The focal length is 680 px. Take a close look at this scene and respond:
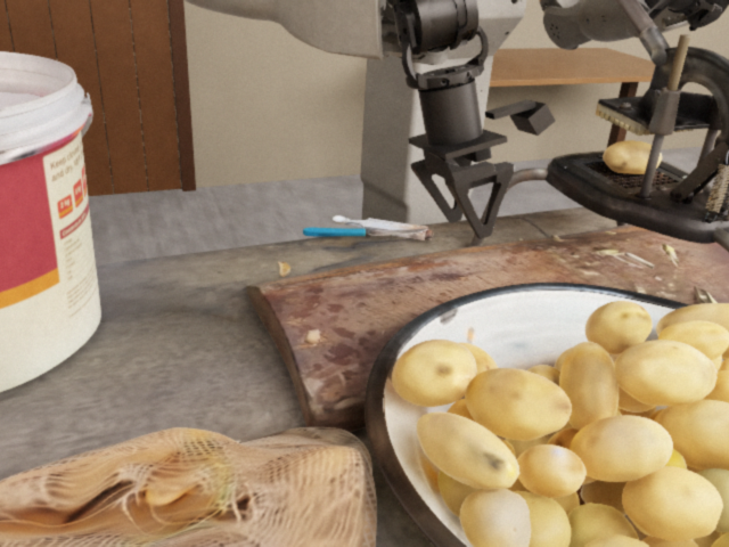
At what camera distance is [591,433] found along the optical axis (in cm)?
51.9

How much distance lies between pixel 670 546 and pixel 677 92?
1.697 feet

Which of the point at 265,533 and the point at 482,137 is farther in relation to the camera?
the point at 482,137

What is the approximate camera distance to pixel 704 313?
670mm

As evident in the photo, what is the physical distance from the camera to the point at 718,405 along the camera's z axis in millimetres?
540

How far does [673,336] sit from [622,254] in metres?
0.375

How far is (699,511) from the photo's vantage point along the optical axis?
0.483 metres

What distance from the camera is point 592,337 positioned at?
62.7cm

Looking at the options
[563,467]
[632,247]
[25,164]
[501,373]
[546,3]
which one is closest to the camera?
[563,467]

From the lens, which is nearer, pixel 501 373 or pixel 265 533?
pixel 265 533

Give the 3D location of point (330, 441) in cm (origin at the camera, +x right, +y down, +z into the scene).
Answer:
(-3.1, 15.5, 62.5)

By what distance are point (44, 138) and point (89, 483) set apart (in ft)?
1.042

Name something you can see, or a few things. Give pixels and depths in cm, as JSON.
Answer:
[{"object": "black fry cutter", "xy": [676, 205], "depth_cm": 83.5}, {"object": "peeled potato", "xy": [613, 449], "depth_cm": 49.5}]

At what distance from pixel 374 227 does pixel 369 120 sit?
0.302 m

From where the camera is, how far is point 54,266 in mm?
703

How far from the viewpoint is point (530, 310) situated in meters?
0.769

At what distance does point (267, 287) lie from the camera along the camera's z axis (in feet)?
2.769

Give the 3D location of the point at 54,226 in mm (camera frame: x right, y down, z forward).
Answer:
(-312, -48, 688)
